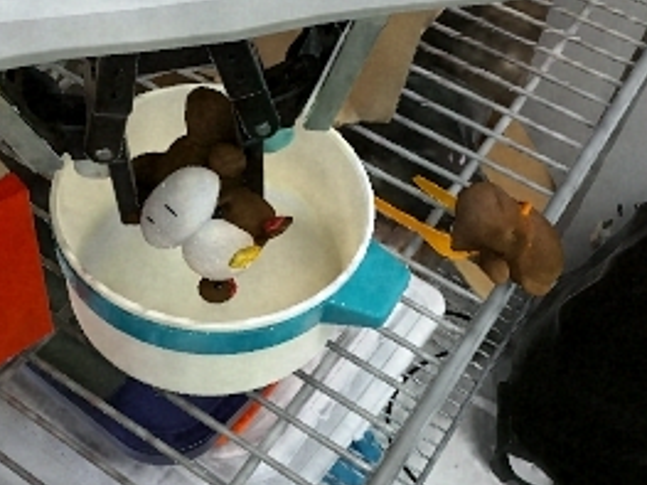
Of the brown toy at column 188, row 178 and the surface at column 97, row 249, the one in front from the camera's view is the brown toy at column 188, row 178.
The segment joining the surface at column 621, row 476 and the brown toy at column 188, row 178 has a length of 0.93 m.
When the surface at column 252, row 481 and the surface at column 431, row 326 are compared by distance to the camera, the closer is the surface at column 252, row 481.
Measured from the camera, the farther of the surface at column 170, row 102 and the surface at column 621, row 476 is the surface at column 621, row 476.
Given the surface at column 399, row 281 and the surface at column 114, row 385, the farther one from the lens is the surface at column 114, row 385.
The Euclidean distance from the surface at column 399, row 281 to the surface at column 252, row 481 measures 0.49 m.
